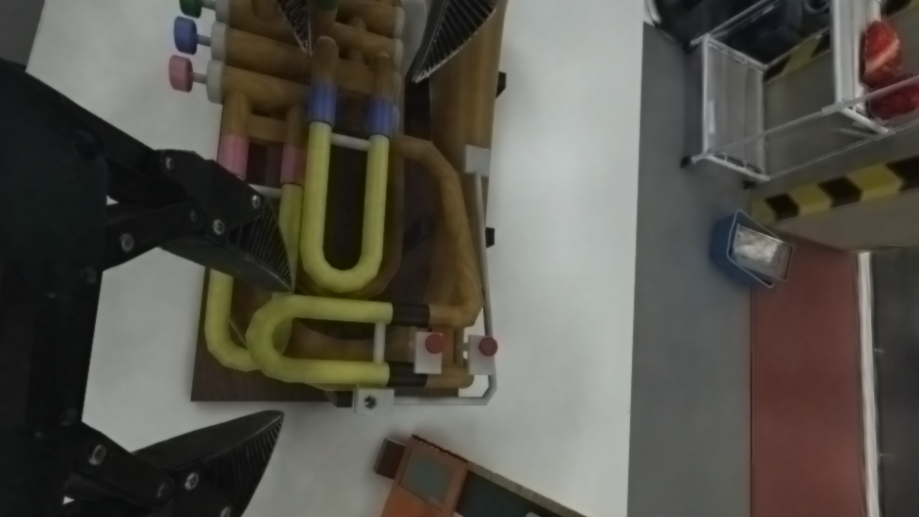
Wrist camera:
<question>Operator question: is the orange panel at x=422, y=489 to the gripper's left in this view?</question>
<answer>No</answer>
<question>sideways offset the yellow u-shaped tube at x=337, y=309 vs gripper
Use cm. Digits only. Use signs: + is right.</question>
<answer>+2.0</answer>
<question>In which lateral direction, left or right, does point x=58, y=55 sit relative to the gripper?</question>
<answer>left</answer>
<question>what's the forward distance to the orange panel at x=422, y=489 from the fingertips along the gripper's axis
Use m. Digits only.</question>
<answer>0.158</answer>
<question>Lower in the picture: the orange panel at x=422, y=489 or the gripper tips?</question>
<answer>The orange panel at x=422, y=489</answer>
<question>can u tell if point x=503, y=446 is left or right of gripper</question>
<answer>right</answer>
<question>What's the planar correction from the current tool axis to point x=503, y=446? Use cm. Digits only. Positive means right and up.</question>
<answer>[+11.6, -9.3]</answer>
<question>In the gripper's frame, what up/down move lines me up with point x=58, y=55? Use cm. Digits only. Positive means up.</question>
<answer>+23.1</answer>
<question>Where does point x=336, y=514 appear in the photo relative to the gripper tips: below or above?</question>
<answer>Below</answer>
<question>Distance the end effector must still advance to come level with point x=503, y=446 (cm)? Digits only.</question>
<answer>24.6</answer>
